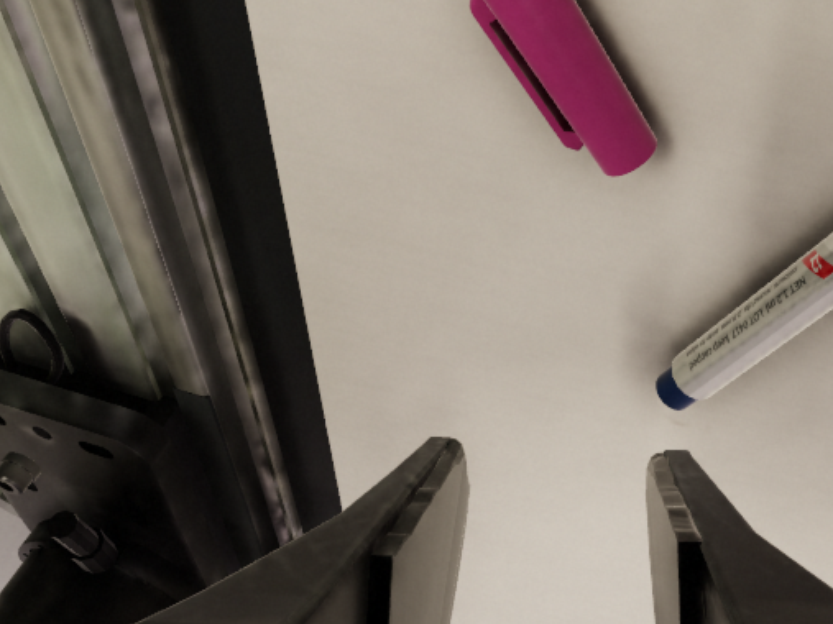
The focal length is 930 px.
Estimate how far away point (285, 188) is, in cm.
19.9
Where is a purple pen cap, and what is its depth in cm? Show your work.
Position in the image: (536, 40)
Opposite edges: (520, 83), (598, 38)
Size in the image = √((598 − 520)² + (83 − 38)²) = 90 px
Physical size ≈ 1.4 cm
Distance from the camera = focal length × physical size ÷ size in the image = 930 × 1.4 ÷ 90 = 14.5 cm
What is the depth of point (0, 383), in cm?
26.8
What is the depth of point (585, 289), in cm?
19.5
